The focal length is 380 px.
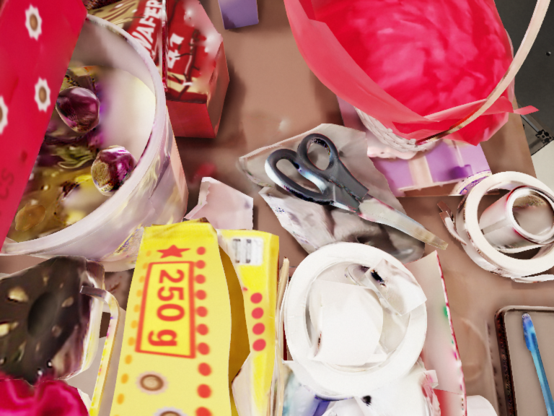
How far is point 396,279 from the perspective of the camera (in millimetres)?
268

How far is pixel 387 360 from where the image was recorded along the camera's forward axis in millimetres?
284

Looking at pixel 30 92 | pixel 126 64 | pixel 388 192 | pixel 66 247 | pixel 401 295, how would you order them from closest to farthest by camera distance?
pixel 30 92 → pixel 66 247 → pixel 401 295 → pixel 126 64 → pixel 388 192

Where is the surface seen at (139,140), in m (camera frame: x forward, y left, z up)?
(0.286, 0.103, 0.050)

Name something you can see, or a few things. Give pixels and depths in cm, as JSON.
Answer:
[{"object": "cream tape roll", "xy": [484, 254], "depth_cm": 35.7}]

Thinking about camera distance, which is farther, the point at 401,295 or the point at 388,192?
the point at 388,192

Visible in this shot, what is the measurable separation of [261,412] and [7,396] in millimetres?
149

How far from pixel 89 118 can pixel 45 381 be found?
182 millimetres

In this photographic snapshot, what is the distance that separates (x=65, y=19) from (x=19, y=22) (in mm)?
44

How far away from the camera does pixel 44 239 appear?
0.215 m

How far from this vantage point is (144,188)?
0.256 m

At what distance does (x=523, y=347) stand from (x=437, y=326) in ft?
0.427

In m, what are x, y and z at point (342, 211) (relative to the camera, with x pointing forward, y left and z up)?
(0.344, -0.059, -0.004)

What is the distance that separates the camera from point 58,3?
0.774 ft

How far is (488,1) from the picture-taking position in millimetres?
352

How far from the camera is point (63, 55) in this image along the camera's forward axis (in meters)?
0.245

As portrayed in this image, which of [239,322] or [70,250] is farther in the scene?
[239,322]

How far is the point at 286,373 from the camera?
0.899 ft
